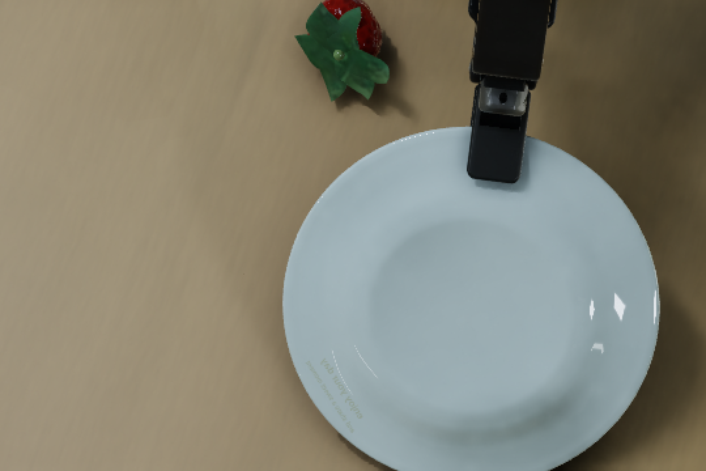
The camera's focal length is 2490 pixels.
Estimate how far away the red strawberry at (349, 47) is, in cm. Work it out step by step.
Real size: about 3.3 cm
Opposite edges: (316, 66), (381, 30)
Size in the image = sqrt((381 - 316)^2 + (66 - 30)^2) = 74 px
Distance = focal length * real size / size in the image = 2490 * 3.3 / 74 = 111.0 cm
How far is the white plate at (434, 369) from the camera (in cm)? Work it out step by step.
Real size: about 15.6 cm
Opposite edges: (282, 298), (658, 298)
Size in the image = 658 - 282 = 376 px
Distance = focal length * real size / size in the image = 2490 * 15.6 / 376 = 103.3 cm
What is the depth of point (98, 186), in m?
1.10
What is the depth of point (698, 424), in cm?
106.3
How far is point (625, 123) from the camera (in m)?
1.11
